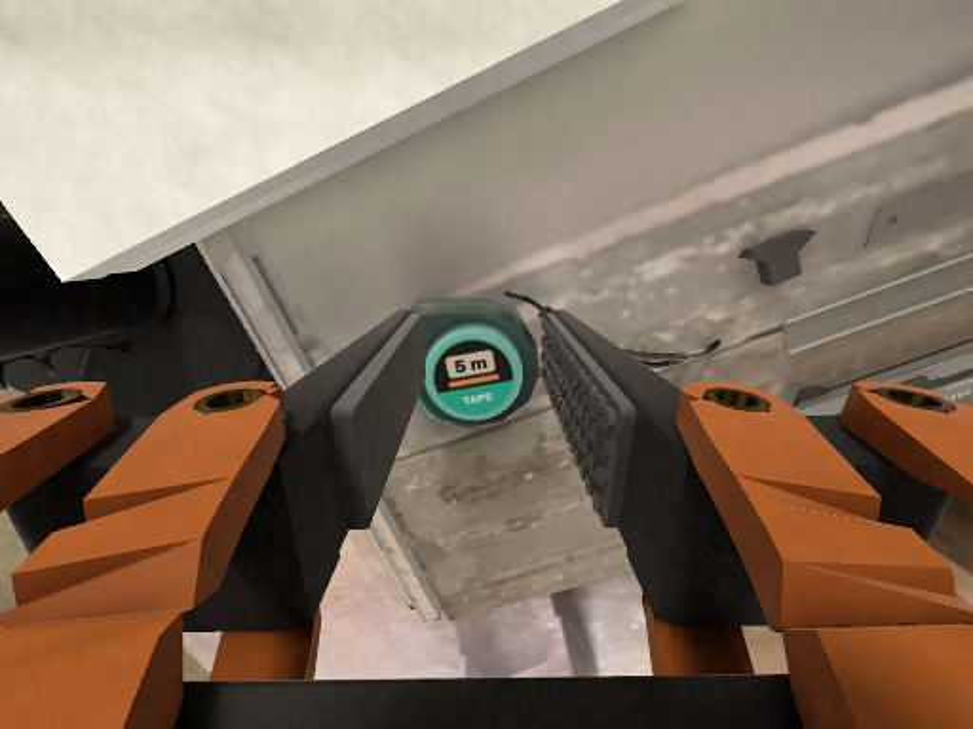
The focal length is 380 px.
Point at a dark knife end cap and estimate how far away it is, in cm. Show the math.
Location: (780, 249)
Endpoints: (774, 237), (790, 278)
Size in pixels = √((790 − 774)² + (278 − 237)²) = 44 px
Real size ≈ 2.4 cm
Distance = focal length × real size ÷ size in pixels = 380 × 2.4 ÷ 44 = 20.7 cm
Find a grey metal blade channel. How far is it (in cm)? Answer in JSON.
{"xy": [840, 312], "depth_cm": 21.1}
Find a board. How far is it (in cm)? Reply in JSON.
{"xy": [616, 25], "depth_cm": 16.2}
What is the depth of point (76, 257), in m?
0.165
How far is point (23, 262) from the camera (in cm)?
39.3
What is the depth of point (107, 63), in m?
0.143
